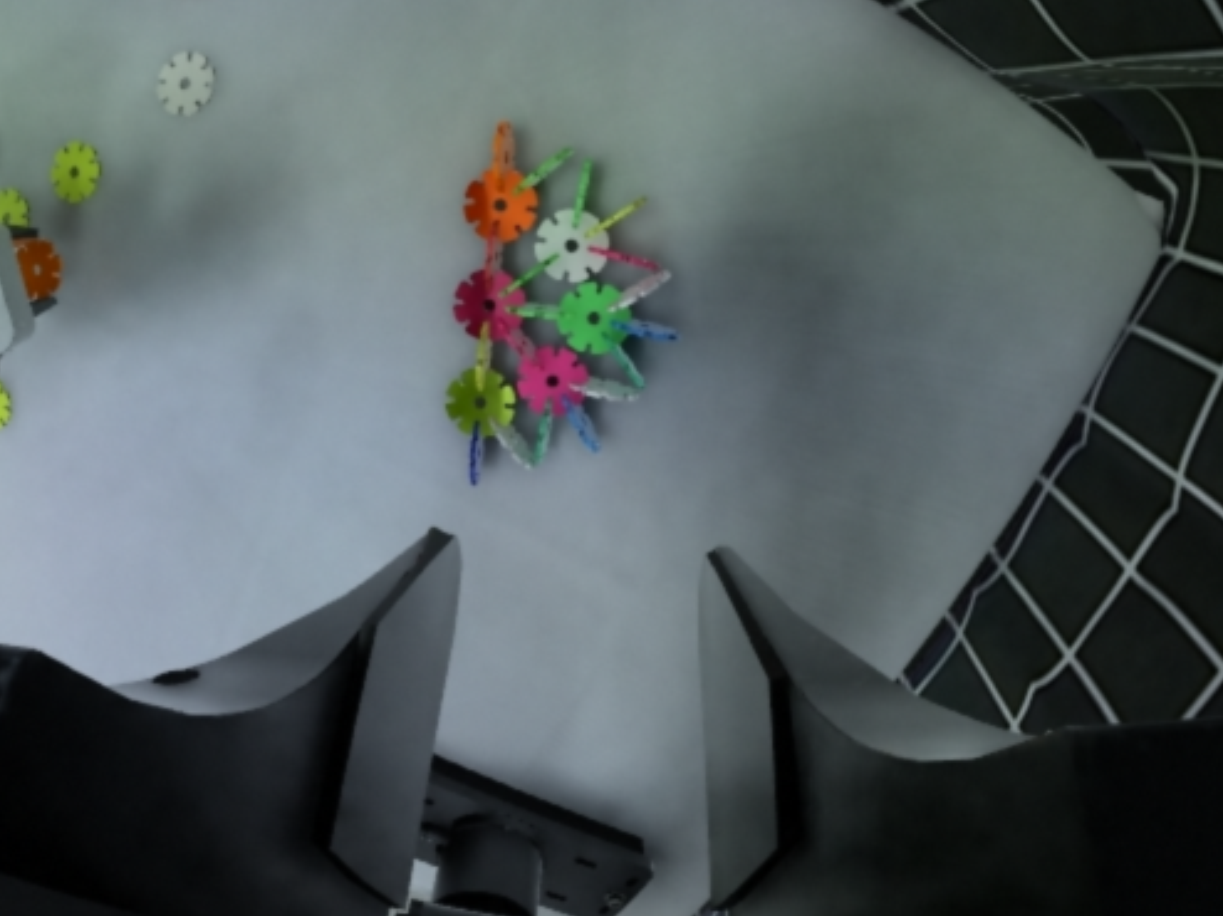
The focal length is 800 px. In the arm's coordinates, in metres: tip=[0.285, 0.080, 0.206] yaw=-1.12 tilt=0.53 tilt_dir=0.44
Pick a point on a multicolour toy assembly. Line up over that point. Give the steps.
Multicolour toy assembly: at (486, 320)
Going straight down, the gripper lands at: (588, 310)
Error right in the picture ≈ -0.044 m
Error up in the picture ≈ -0.003 m
Picture right, in the arm's axes = (cos(yaw), sin(yaw)) = (cos(-1.12), sin(-1.12)) = (0.436, -0.900)
Picture up, in the arm's axes = (-sin(yaw), cos(yaw)) = (0.900, 0.436)
Move = error right × picture right + error up × picture up = -0.044 × (0.436, -0.900) + (-0.003) × (0.900, 0.436) = (-0.022, 0.038) m
Target = tip + move = (0.285, 0.080) + (-0.022, 0.038) = (0.263, 0.118) m
Length of the move = √((-0.022)² + 0.038²) = 0.044 m
Already lined up (within 0.02 m)? 0.044 ≥ 0.02, so no
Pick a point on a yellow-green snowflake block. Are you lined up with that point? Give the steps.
Yellow-green snowflake block: at (82, 167)
Going straight down, the gripper lands at: (588, 310)
Error right in the picture ≈ -0.256 m
Error up in the picture ≈ 0.079 m
Picture right, in the arm's axes = (cos(yaw), sin(yaw)) = (cos(-1.12), sin(-1.12)) = (0.436, -0.900)
Picture up, in the arm's axes = (-sin(yaw), cos(yaw)) = (0.900, 0.436)
Move = error right × picture right + error up × picture up = -0.256 × (0.436, -0.900) + 0.079 × (0.900, 0.436) = (-0.041, 0.265) m
Target = tip + move = (0.285, 0.080) + (-0.041, 0.265) = (0.244, 0.345) m
Length of the move = √((-0.041)² + 0.265²) = 0.268 m
Lined up (within 0.02 m)? 0.268 ≥ 0.02, so no
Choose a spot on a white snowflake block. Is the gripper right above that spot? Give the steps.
White snowflake block: at (196, 92)
Going straight down, the gripper lands at: (588, 310)
Error right in the picture ≈ -0.188 m
Error up in the picture ≈ 0.108 m
Picture right, in the arm's axes = (cos(yaw), sin(yaw)) = (cos(-1.12), sin(-1.12)) = (0.436, -0.900)
Picture up, in the arm's axes = (-sin(yaw), cos(yaw)) = (0.900, 0.436)
Move = error right × picture right + error up × picture up = -0.188 × (0.436, -0.900) + 0.108 × (0.900, 0.436) = (0.015, 0.216) m
Target = tip + move = (0.285, 0.080) + (0.015, 0.216) = (0.300, 0.296) m
Length of the move = √(0.015² + 0.216²) = 0.217 m
Lined up (within 0.02 m)? 0.217 ≥ 0.02, so no
